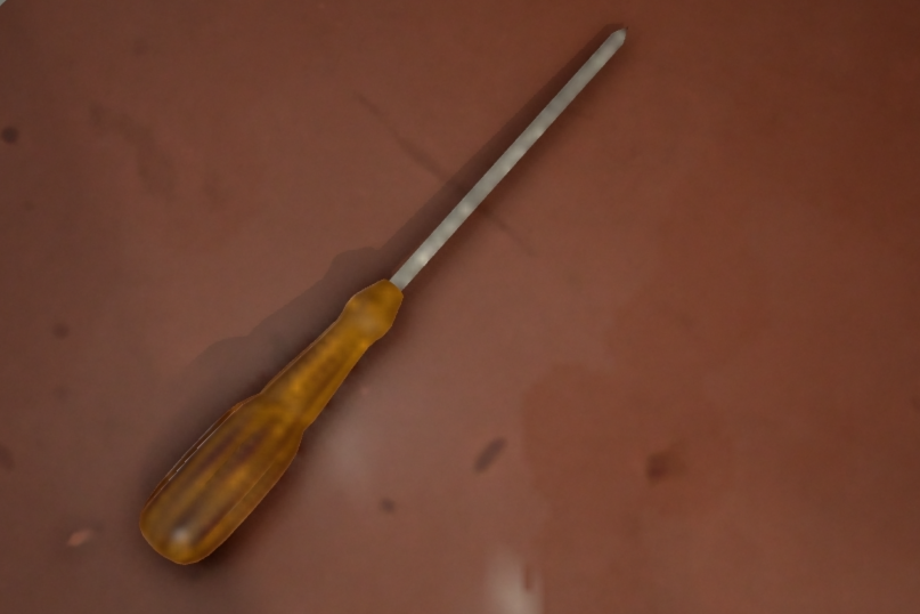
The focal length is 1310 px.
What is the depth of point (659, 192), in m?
0.409
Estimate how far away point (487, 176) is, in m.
0.401
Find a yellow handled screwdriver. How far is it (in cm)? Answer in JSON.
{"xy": [218, 457], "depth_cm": 36.1}
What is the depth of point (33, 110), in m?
0.417
